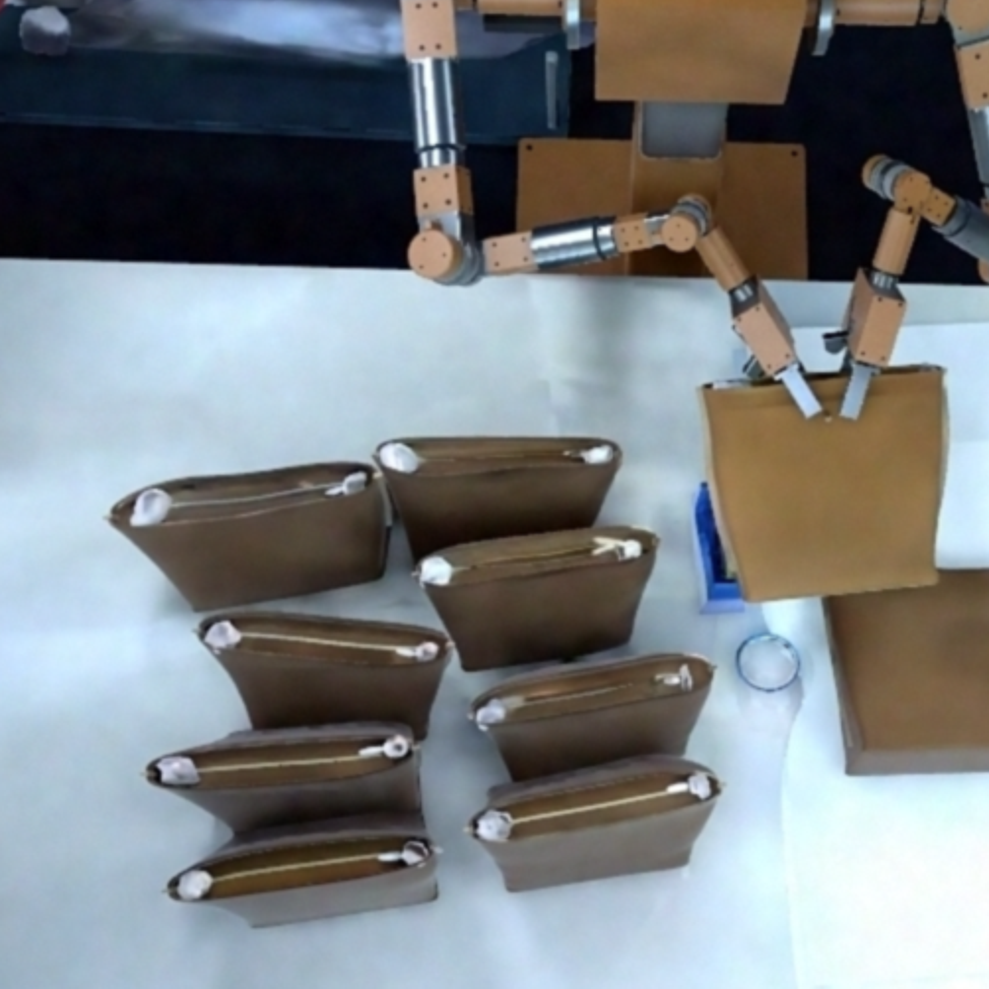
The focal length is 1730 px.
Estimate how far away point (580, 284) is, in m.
2.747
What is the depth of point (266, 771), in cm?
224.3
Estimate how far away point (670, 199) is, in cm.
280.7
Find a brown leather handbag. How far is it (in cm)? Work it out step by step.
Location: (816, 495)
Endpoints: (709, 493), (947, 469)
Span in pixels = √((947 − 709)² + (493 − 469)²) = 239 px
Physical span ≈ 32.0 cm
Depth = focal length × physical span / span in pixels = 1730 × 32.0 / 239 = 231.6 cm
